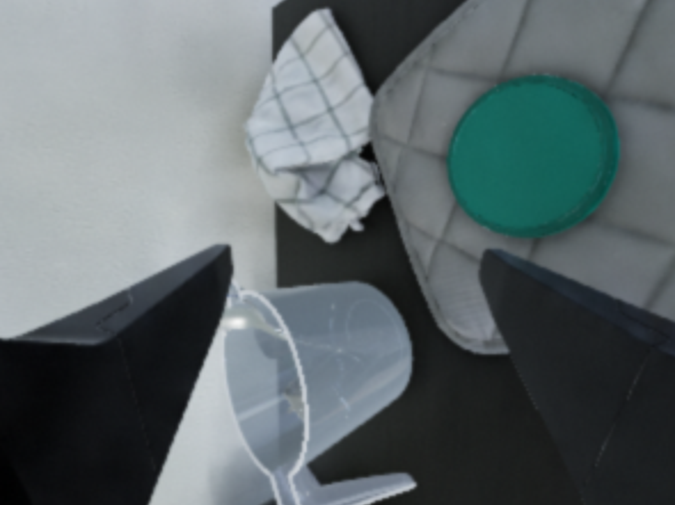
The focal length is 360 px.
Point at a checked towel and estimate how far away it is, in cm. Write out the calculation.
Position in the image: (326, 167)
Edge pixels: (251, 163), (370, 104)
Size in pixels = sqrt((370 - 251)**2 + (163 - 104)**2) = 133 px
True size ~ 11.2 cm
Depth = focal length * true size / size in pixels = 360 * 11.2 / 133 = 30.3 cm
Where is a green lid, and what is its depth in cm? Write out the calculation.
Position in the image: (568, 147)
Edge pixels: (533, 75), (533, 237)
Size in pixels = 237 - 75 = 162 px
True size ~ 8.6 cm
Depth = focal length * true size / size in pixels = 360 * 8.6 / 162 = 19.1 cm
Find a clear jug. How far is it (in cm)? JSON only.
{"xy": [358, 366], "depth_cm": 24.6}
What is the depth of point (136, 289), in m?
0.075
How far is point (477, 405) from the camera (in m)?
0.257
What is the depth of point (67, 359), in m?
0.049
